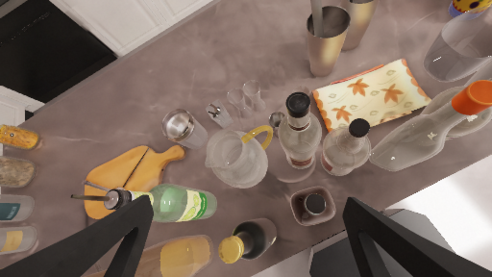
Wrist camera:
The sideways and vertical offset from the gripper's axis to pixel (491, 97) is 261 millimeters to the right and 13 millimeters up.
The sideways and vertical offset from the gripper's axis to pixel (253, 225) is 10 millimeters to the right and 225 millimeters down.
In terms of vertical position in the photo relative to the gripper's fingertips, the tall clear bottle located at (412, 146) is further up.
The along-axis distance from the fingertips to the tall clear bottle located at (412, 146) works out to 224 millimeters.
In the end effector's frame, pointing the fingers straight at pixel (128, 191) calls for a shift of 179 millimeters to the left and 139 millimeters down.
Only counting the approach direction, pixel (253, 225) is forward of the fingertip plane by 170 millimeters.
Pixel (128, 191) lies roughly 277 millimeters from the fingertips.
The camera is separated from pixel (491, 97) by 225 millimeters.
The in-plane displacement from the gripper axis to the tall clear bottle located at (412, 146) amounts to 274 millimeters to the right and 96 millimeters down.
